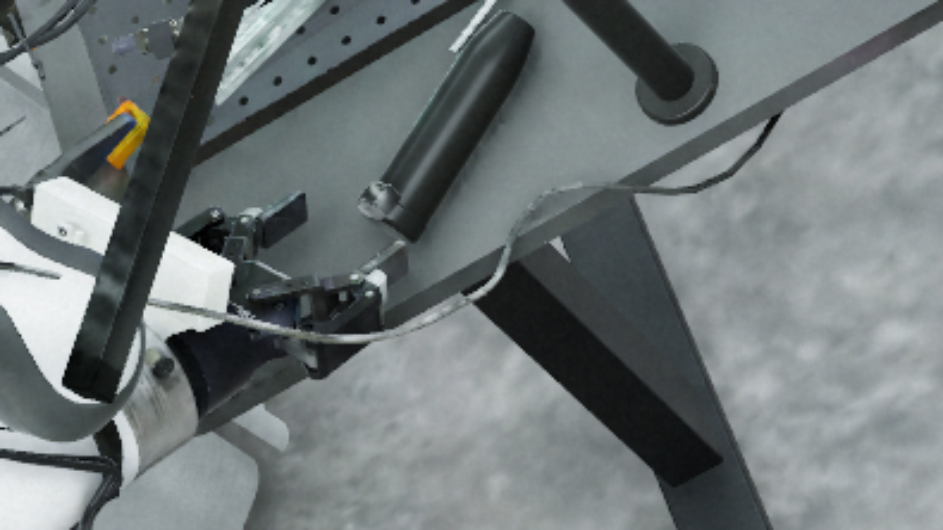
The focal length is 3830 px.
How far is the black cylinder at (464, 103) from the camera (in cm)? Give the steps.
Real size ≈ 15.2 cm
Edges: (382, 228), (521, 19)
Apparent size = √((521 − 382)² + (228 − 19)²) = 251 px
Distance = focal length × real size ÷ apparent size = 3830 × 15.2 ÷ 251 = 231.9 cm
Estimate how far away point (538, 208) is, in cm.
226.1
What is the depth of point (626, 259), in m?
3.206
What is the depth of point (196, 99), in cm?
190.6
